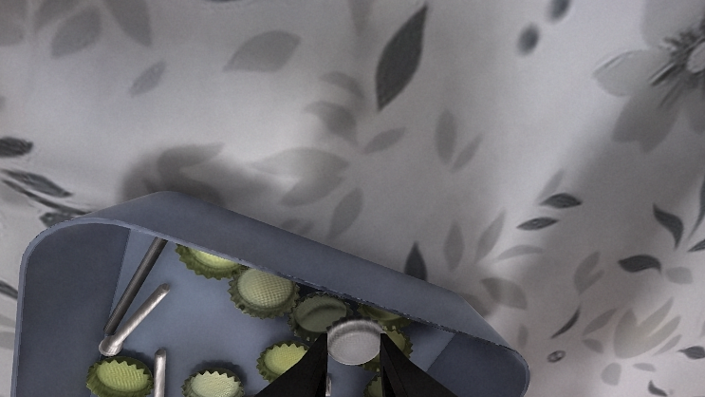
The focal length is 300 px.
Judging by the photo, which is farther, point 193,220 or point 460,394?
point 460,394

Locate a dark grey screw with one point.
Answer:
(121, 311)

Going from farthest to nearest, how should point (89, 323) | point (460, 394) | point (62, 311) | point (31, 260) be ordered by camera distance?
1. point (460, 394)
2. point (89, 323)
3. point (62, 311)
4. point (31, 260)

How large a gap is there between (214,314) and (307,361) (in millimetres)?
60

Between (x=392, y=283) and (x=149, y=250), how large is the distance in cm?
10.1

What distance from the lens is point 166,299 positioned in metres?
0.140

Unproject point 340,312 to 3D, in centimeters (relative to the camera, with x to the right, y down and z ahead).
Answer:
(-0.6, 5.8, 15.1)

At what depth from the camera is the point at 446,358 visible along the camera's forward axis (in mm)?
164

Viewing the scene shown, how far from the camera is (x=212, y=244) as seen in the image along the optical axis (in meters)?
0.091

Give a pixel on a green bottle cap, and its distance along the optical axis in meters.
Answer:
(251, 299), 0.142 meters

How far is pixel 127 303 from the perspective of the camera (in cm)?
13.4

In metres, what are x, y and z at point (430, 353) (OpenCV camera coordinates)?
(0.043, 0.087, 0.168)

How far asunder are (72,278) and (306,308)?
91 millimetres

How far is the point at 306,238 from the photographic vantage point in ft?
0.438

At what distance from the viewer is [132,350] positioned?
0.151m

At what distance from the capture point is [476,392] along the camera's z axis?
0.144 metres

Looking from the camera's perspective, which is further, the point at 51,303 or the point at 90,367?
the point at 90,367

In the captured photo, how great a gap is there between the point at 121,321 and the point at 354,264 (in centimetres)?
11.6

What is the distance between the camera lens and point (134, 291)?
131 millimetres

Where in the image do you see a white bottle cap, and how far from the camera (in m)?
[361,340], 0.144 m
